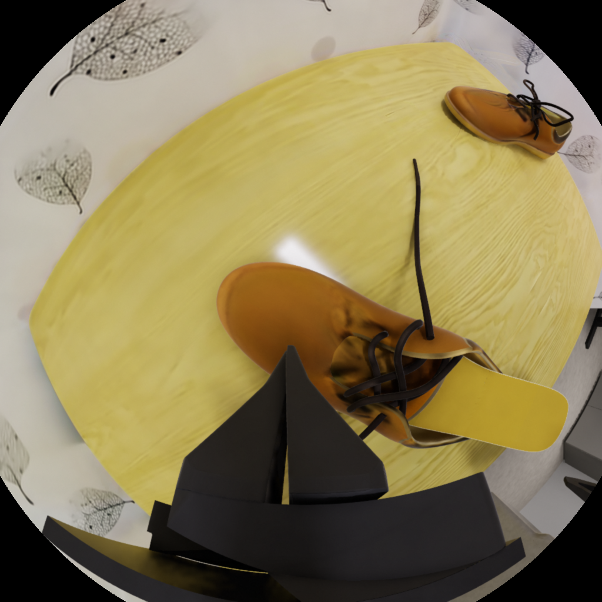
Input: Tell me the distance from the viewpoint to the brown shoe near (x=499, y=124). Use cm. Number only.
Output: 18
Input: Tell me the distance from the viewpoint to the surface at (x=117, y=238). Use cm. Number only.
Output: 21
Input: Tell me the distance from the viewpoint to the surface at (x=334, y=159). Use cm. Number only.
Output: 21
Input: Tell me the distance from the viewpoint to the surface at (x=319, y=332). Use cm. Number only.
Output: 15
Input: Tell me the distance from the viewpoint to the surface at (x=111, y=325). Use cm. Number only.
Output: 21
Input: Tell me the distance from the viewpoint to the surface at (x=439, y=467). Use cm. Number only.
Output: 21
